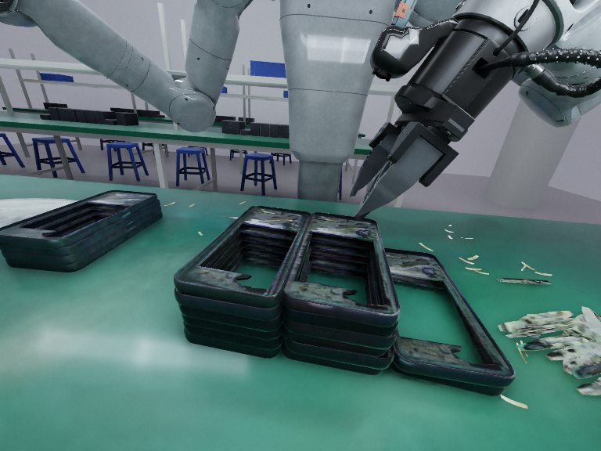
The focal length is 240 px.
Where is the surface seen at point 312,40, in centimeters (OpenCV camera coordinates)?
(2.2, -33.4, 43.9)

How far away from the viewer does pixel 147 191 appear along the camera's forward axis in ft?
1.70

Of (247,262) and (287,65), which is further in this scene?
(287,65)

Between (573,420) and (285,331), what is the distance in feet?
0.64

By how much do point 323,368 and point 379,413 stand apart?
44 millimetres

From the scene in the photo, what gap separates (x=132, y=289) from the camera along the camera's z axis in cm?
24.1

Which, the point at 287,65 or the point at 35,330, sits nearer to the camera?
the point at 35,330

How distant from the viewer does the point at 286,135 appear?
1.99m

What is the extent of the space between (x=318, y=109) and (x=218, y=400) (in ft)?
1.62

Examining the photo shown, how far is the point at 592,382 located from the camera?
0.598ft

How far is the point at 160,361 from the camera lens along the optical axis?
0.573ft

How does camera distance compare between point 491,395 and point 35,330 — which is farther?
point 35,330

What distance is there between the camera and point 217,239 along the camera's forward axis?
0.762ft

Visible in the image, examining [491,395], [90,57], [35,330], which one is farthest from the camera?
[90,57]

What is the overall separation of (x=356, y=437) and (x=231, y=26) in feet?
2.12

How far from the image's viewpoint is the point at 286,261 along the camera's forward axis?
204mm

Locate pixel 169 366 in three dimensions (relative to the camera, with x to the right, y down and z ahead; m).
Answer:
(-0.092, 0.100, 0.171)

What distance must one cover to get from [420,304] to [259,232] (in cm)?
18.5

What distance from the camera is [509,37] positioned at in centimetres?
16.9

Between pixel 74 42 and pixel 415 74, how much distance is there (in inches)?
20.86

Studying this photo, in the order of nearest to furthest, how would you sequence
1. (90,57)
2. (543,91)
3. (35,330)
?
(35,330)
(543,91)
(90,57)

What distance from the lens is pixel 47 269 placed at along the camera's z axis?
0.26 m

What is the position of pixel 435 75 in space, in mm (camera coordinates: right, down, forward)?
(110, -122, 197)
